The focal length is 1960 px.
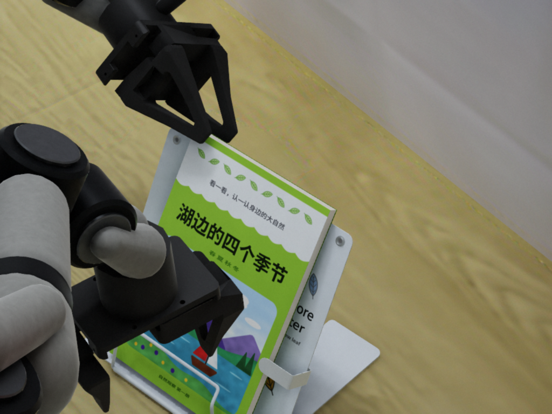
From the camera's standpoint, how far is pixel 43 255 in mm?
1156

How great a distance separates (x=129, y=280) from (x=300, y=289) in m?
0.237

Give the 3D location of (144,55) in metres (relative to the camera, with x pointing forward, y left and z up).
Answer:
(1.635, 0.110, 0.126)

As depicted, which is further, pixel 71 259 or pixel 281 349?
pixel 281 349

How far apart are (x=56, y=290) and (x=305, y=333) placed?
19.03 inches

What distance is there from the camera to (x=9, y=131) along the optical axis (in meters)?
1.278

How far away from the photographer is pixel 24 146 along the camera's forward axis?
1.261m

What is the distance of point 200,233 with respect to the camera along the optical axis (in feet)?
5.320

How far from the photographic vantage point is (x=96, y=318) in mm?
1403

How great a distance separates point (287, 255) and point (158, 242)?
0.228m

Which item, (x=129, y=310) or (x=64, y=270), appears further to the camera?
(x=129, y=310)

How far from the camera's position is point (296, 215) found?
156.5 cm

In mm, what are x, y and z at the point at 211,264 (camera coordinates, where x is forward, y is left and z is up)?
(1462, 48, -43)

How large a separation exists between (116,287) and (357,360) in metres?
0.353

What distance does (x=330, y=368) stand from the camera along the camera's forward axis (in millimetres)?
1665

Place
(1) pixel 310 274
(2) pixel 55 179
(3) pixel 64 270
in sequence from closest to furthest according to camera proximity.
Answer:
(3) pixel 64 270
(2) pixel 55 179
(1) pixel 310 274

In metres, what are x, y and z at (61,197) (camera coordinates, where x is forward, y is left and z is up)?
(1.243, 0.136, 0.006)

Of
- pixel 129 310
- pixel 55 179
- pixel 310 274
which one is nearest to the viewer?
pixel 55 179

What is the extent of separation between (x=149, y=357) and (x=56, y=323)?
0.582 m

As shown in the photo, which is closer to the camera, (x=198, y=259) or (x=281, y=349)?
(x=198, y=259)

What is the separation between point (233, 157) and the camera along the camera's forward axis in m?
1.599

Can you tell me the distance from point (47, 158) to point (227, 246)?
368mm

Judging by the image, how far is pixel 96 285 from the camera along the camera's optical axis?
1.425m
